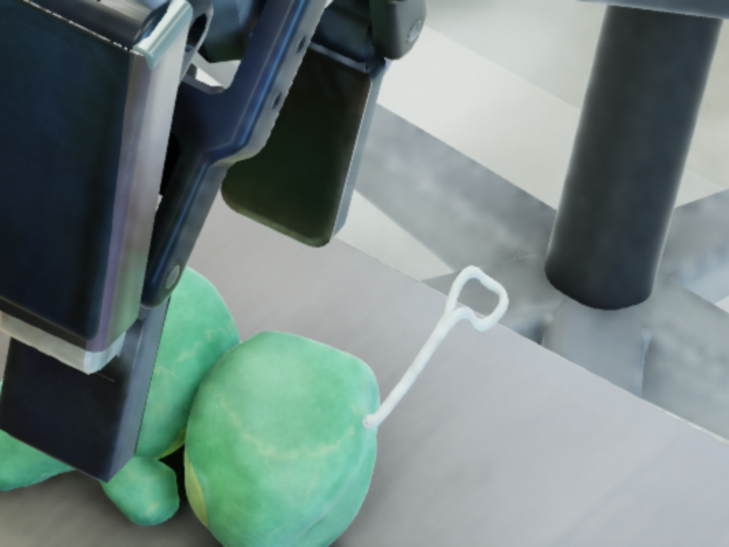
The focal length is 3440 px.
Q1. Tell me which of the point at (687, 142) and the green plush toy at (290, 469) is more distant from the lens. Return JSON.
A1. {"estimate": "point at (687, 142)"}

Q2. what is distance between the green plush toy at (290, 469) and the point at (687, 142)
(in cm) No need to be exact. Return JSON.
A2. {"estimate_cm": 94}

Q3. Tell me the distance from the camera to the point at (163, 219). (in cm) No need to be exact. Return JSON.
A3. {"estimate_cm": 50}

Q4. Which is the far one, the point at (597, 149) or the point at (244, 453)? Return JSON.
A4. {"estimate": "point at (597, 149)"}

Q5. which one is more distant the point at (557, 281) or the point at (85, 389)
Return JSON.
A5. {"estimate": "point at (557, 281)"}

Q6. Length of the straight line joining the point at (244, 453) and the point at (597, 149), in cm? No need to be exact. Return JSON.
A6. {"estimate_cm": 93}

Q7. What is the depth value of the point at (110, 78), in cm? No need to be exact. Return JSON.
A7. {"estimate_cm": 45}

